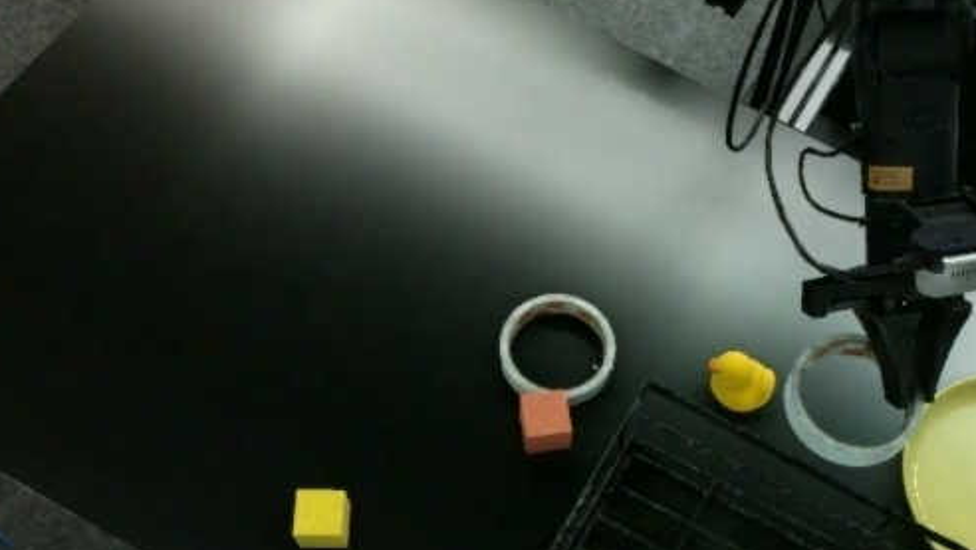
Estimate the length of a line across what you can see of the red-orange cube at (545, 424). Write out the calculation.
Physical size ≈ 4.5 cm
Edge pixels: (541, 393), (549, 450)
Size in pixels = sqrt((549 - 541)^2 + (450 - 393)^2) = 58 px
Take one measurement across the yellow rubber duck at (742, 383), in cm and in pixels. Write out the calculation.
Physical size ≈ 5.5 cm
Edge pixels: (708, 367), (769, 397)
Size in pixels = sqrt((769 - 708)^2 + (397 - 367)^2) = 68 px
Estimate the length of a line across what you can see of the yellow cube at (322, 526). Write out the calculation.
Physical size ≈ 4.3 cm
Edge pixels: (322, 490), (322, 548)
Size in pixels = 548 - 490 = 58 px
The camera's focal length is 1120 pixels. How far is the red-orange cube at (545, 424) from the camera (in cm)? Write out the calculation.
Depth = focal length * physical size / size in pixels = 1120 * 4.5 / 58 = 86.9 cm
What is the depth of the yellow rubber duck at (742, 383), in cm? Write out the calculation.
Depth = focal length * physical size / size in pixels = 1120 * 5.5 / 68 = 90.6 cm
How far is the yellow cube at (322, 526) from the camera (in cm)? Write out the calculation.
Depth = focal length * physical size / size in pixels = 1120 * 4.3 / 58 = 83.0 cm
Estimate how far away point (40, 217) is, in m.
0.900
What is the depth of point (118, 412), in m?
0.849
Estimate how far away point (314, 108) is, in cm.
96.7
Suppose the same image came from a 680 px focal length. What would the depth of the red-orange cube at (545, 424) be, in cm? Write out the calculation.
Depth = focal length * physical size / size in pixels = 680 * 4.5 / 58 = 52.8 cm
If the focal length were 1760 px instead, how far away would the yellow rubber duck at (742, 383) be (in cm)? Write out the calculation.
Depth = focal length * physical size / size in pixels = 1760 * 5.5 / 68 = 142.4 cm
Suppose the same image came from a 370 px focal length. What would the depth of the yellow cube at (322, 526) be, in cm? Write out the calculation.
Depth = focal length * physical size / size in pixels = 370 * 4.3 / 58 = 27.4 cm
